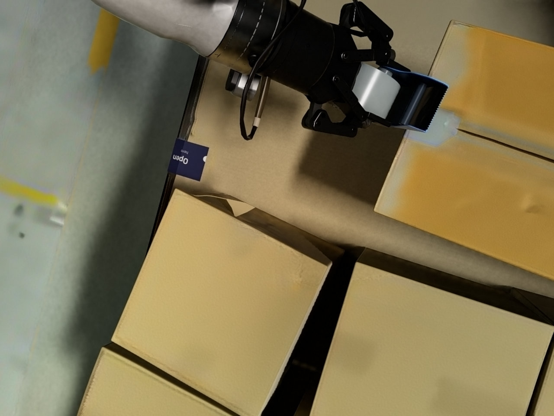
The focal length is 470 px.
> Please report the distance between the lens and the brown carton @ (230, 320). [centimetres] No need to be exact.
69 centimetres
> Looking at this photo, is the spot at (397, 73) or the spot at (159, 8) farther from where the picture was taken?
the spot at (397, 73)
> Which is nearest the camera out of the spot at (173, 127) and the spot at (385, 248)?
the spot at (385, 248)
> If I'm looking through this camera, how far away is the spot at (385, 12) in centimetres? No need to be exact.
87 centimetres
